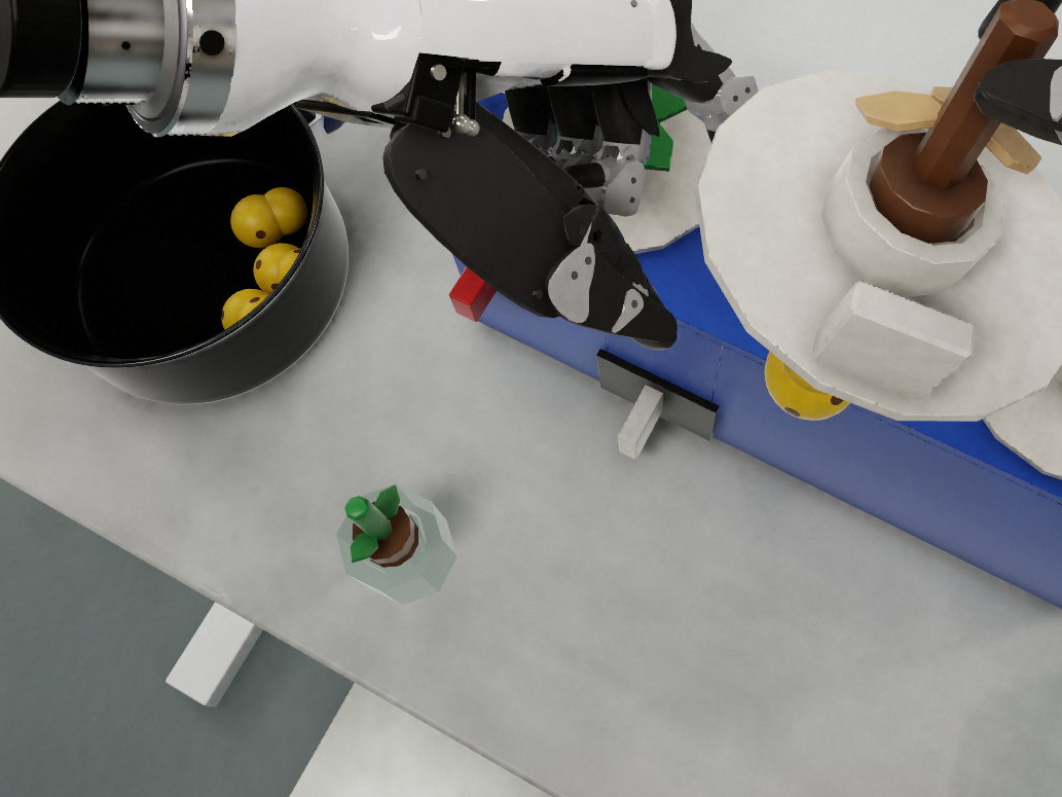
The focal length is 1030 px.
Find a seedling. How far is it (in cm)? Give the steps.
Position in the image: (379, 538)
Opposite edges: (352, 533), (415, 522)
Span in the image = √((415 - 352)² + (533 - 522)²) = 64 px
Actual span ≈ 2.8 cm
Distance from the camera = focal length · actual span / span in the image = 1030 · 2.8 / 64 = 45.1 cm
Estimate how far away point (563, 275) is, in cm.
27.7
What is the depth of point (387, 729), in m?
1.157
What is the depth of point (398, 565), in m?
0.476
